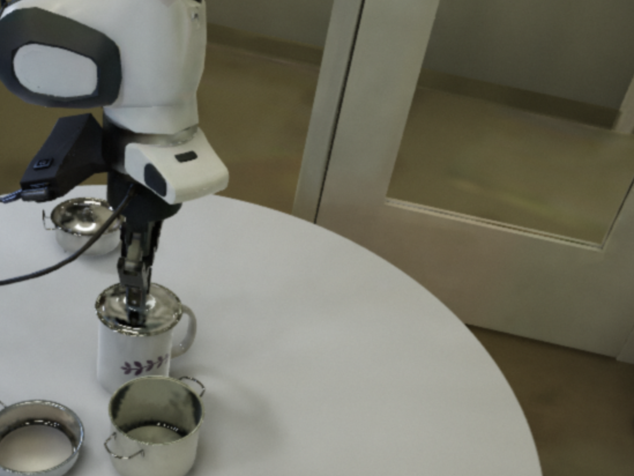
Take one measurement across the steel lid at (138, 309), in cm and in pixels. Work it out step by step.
Actual size: about 9.5 cm
Edge pixels: (94, 309), (182, 309)
Apparent size = 182 - 94 = 88 px
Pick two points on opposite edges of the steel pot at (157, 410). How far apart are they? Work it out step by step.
Actual size: about 8.7 cm
Edge pixels: (111, 424), (198, 435)
Apparent size = sqrt((198 - 111)^2 + (435 - 424)^2) = 88 px
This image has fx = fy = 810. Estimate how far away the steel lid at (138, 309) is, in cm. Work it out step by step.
Depth = focal length * actual size / apparent size = 810 * 9.5 / 88 = 87.4 cm
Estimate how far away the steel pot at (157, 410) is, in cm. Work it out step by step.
Depth = focal length * actual size / apparent size = 810 * 8.7 / 88 = 80.1 cm
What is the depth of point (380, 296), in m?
1.15
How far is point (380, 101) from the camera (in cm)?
202.4
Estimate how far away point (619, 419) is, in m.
2.13
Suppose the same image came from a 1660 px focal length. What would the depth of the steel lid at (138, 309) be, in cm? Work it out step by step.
Depth = focal length * actual size / apparent size = 1660 * 9.5 / 88 = 179.2 cm
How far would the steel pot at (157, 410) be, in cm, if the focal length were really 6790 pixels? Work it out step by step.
Depth = focal length * actual size / apparent size = 6790 * 8.7 / 88 = 671.3 cm
